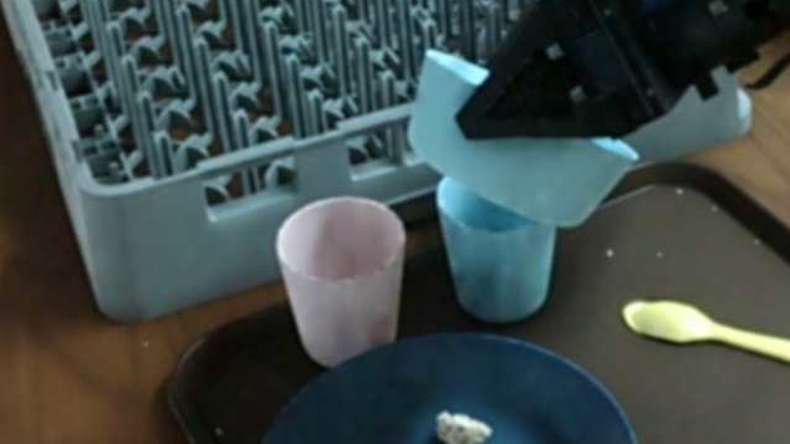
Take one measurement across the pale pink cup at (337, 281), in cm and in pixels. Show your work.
Real size ~ 6.9 cm
Edge pixels: (290, 295), (402, 262)
Size in the image = sqrt((402 - 290)**2 + (295 - 262)**2) = 117 px
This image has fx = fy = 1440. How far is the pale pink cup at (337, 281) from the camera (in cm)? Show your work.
Distance from the camera = focal length * real size / size in the image = 1440 * 6.9 / 117 = 84.9 cm
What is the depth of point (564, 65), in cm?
64.4
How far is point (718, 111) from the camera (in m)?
1.060
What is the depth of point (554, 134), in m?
0.649
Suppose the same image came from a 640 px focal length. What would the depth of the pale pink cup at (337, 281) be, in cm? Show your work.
Distance from the camera = focal length * real size / size in the image = 640 * 6.9 / 117 = 37.7 cm
